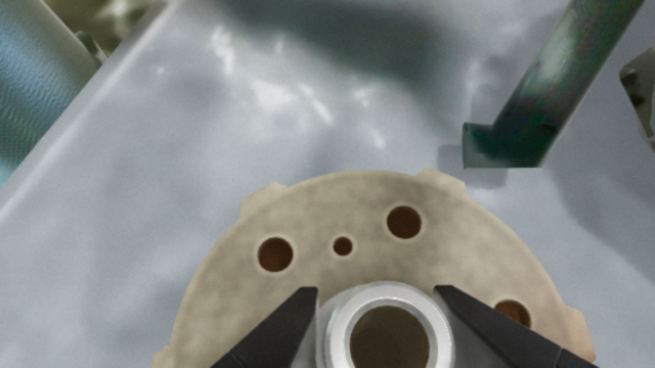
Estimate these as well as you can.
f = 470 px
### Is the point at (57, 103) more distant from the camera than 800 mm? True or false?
False

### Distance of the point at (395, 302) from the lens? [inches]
Approximately 3.3 in

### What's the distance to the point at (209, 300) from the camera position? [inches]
Approximately 4.6 in

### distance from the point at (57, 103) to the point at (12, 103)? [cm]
Approximately 3.7 cm

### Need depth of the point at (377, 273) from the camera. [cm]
Approximately 11.9 cm

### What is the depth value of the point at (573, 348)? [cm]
Approximately 11.2 cm

